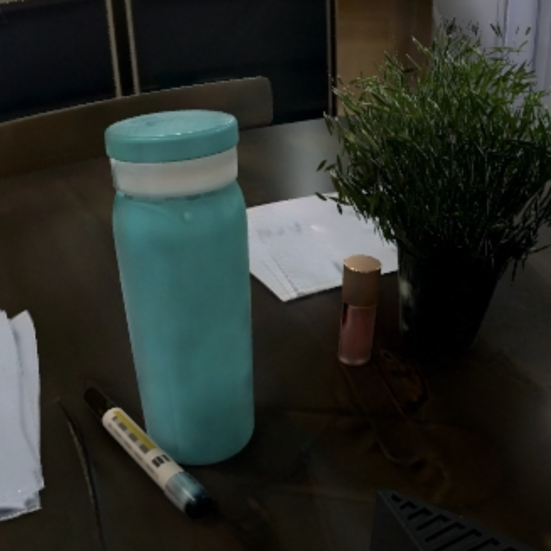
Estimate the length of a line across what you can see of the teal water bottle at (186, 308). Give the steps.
Real span ≈ 6.6 cm
Edges: (126, 314), (251, 303)
Apparent span = √((251 − 126)² + (314 − 303)²) = 125 px
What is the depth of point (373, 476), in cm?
31.3
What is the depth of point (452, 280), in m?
0.360
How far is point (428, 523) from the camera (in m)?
0.110
